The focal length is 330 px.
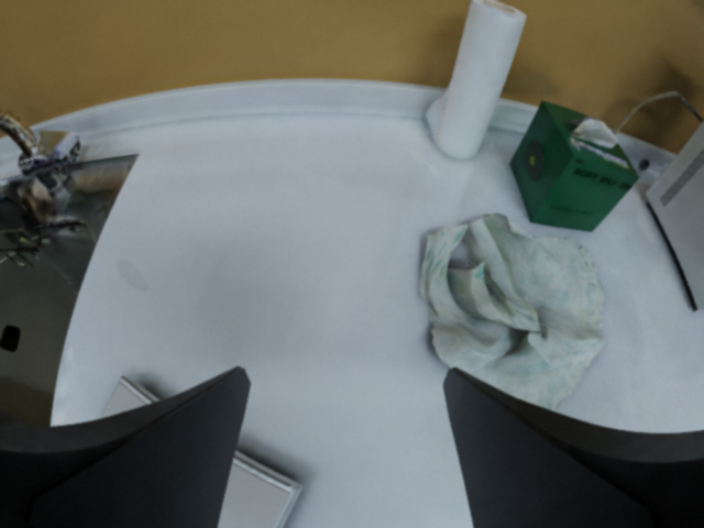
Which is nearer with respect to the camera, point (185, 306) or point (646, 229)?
point (185, 306)

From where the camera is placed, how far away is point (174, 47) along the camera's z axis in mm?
352

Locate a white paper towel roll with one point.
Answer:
(477, 66)

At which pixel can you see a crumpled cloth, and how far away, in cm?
(507, 315), 26.9 cm

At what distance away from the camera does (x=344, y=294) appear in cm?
30.8

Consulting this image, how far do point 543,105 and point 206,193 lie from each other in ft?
1.414

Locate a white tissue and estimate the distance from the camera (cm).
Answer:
(595, 129), 27.6 cm

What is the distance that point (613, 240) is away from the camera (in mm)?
374

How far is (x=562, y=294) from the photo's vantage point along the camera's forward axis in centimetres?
30.0

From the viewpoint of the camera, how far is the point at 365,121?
449 mm

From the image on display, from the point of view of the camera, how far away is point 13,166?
1.280 ft

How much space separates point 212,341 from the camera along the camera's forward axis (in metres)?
0.274

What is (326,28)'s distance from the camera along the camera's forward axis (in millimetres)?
359

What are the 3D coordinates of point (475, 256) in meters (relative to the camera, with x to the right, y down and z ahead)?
(0.130, -0.008, 0.327)

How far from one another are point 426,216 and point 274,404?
254mm

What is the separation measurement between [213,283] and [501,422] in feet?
0.965

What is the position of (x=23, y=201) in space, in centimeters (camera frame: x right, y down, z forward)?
(-58.9, -11.2, 36.5)

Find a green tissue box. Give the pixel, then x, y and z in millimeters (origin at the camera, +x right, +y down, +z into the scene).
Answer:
(597, 175), at (278, -100, 286)

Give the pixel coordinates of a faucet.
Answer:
[35, 158]

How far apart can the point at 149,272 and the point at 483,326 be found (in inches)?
13.51

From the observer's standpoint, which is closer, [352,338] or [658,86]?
[352,338]

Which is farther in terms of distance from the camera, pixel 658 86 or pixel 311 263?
pixel 658 86
